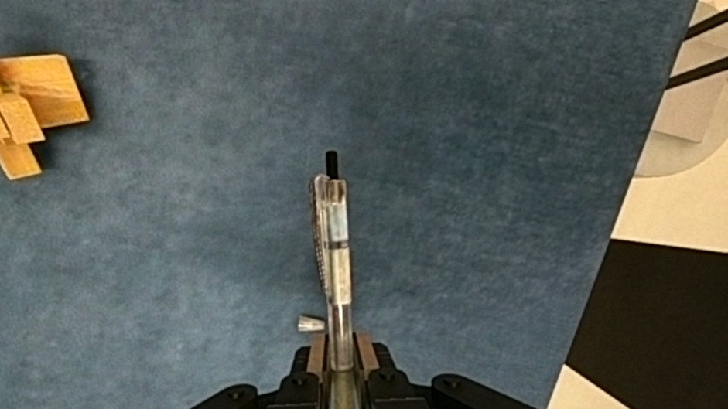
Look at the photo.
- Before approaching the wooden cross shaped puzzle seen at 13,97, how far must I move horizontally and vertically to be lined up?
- 14.0 cm left / 11.0 cm up
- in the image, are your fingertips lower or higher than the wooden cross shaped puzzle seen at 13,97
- lower
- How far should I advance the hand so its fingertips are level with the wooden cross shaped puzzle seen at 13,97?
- approx. 2.1 cm
